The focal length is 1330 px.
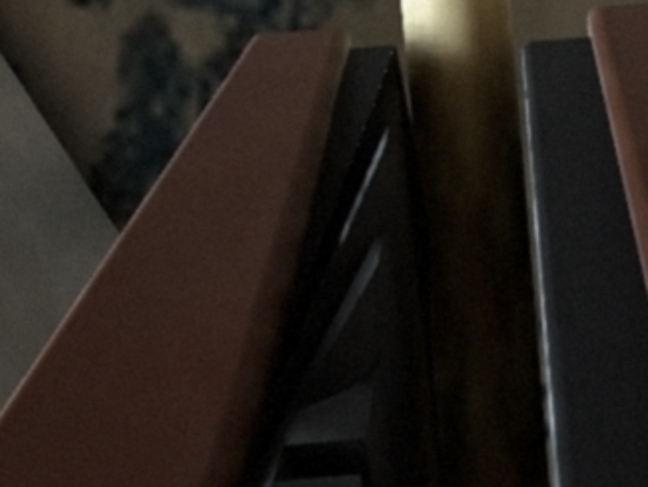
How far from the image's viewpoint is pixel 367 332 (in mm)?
38

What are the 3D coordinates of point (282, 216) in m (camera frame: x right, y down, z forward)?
(-0.001, -0.001, 0.043)

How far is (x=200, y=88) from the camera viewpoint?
16.8cm

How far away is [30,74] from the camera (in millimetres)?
169

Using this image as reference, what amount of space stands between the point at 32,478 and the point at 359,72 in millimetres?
28

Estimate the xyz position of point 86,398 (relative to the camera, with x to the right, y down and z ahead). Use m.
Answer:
(-0.006, 0.004, 0.035)

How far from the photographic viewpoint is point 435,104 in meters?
0.06

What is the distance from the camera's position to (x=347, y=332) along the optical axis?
3.8cm

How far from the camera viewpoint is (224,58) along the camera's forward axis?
0.545 ft

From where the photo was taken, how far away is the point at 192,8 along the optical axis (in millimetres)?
164

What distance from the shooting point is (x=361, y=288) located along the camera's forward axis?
0.129 feet

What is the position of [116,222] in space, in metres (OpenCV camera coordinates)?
(-0.026, -0.003, 0.175)

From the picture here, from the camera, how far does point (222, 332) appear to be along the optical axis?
0.121 feet
